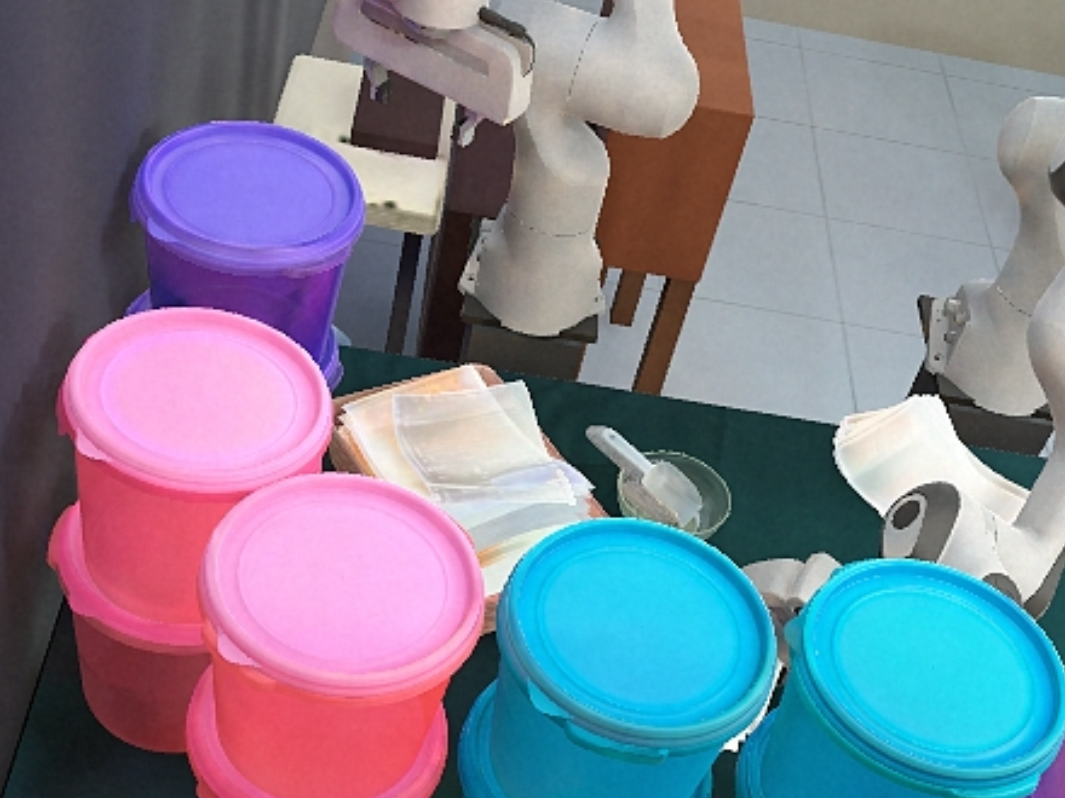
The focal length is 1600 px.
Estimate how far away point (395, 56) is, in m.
1.468
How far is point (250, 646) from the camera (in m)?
1.114
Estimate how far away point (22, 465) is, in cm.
130.7
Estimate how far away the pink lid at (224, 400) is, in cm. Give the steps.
Real size ≈ 20.7 cm
Opposite edges: (63, 400), (330, 400)
Apparent size = 330 − 63 = 267 px
Depth = focal length × real size / apparent size = 1600 × 20.7 / 267 = 124.0 cm
